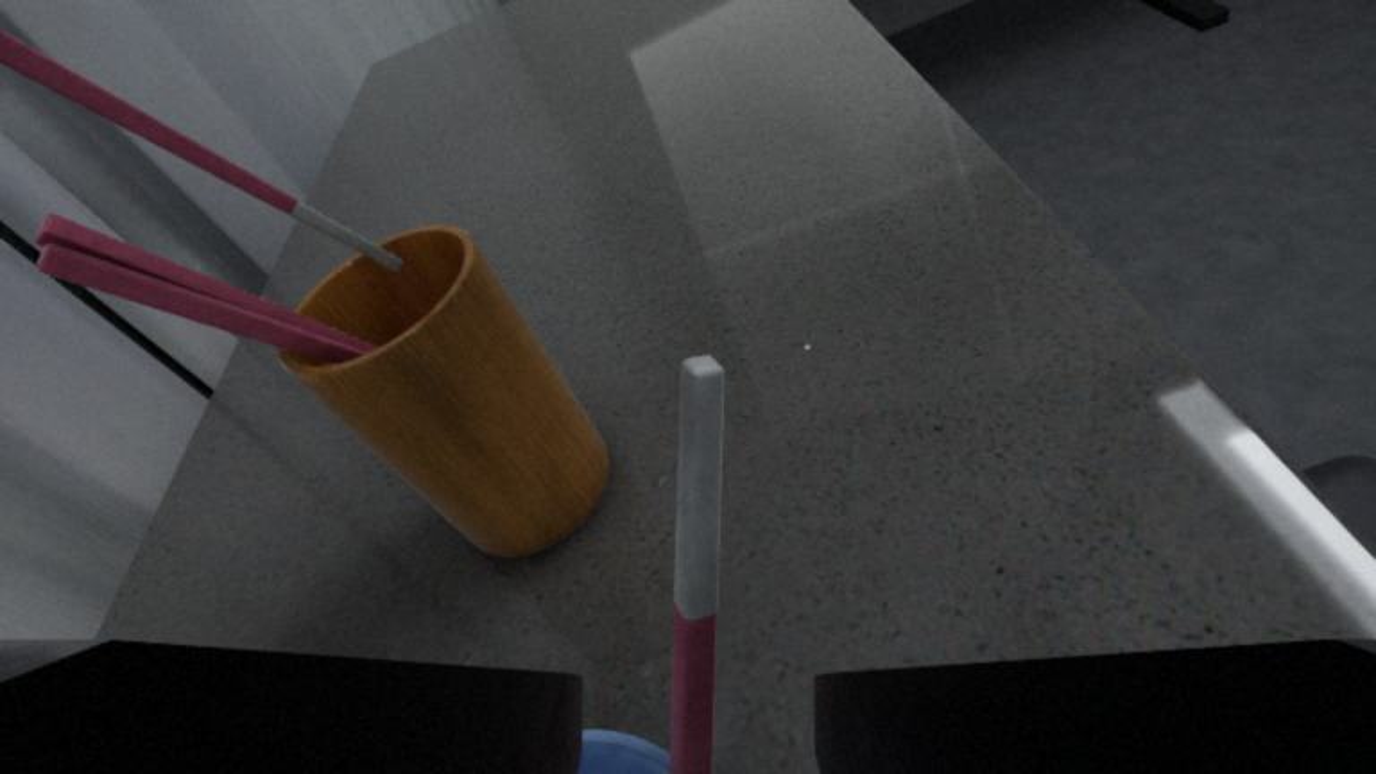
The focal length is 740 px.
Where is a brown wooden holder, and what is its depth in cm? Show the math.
Location: (520, 464)
Edge pixels: (341, 265), (589, 513)
Apparent size = √((589 - 341)² + (513 - 265)²) = 351 px
Actual size ≈ 14.8 cm
Distance = focal length · actual size / apparent size = 740 · 14.8 / 351 = 31.2 cm
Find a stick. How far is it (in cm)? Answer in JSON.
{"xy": [705, 459], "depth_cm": 9.3}
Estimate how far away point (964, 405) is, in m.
0.312
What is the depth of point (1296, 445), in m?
1.158
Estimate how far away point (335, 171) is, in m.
0.780
